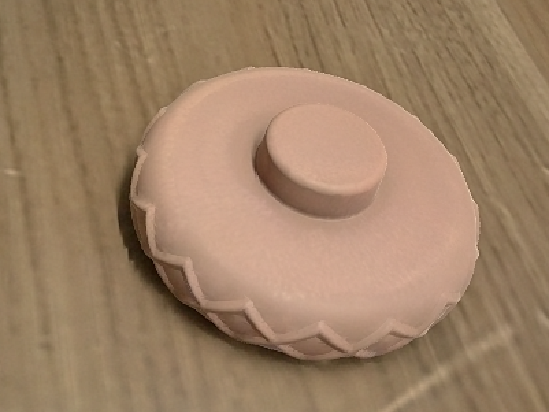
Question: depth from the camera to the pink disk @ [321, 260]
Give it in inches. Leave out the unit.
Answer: 6.3

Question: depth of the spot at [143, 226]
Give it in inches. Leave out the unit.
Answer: 6.5

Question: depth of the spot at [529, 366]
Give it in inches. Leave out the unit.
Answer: 7.0

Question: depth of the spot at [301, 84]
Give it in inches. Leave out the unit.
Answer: 7.7

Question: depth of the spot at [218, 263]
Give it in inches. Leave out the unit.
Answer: 6.1

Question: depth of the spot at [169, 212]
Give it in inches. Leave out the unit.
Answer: 6.4

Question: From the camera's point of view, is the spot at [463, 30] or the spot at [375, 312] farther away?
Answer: spot at [463, 30]

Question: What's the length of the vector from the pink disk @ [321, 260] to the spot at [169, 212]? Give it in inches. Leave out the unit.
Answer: 1.2

